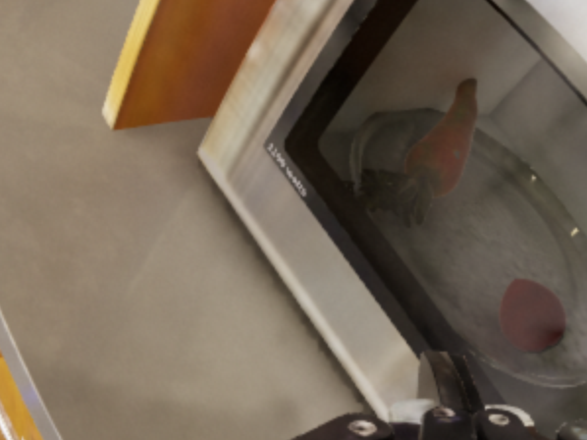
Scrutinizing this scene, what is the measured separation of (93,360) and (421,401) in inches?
8.20

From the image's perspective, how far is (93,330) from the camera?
0.991 ft

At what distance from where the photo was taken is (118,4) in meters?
0.504

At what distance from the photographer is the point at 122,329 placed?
311mm

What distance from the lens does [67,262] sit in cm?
32.2

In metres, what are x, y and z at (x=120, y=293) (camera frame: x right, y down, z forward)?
(-0.098, 0.039, 0.325)

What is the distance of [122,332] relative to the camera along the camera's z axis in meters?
0.310

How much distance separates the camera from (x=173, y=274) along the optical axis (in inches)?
13.77

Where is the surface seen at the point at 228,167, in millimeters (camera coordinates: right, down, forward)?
(-41, -34, 379)

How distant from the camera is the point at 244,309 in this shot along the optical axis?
0.357m

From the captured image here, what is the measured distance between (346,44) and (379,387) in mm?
187

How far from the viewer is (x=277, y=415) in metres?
0.319

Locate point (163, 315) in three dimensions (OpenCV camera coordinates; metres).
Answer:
(-0.074, 0.052, 0.328)

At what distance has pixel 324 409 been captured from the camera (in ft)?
1.100
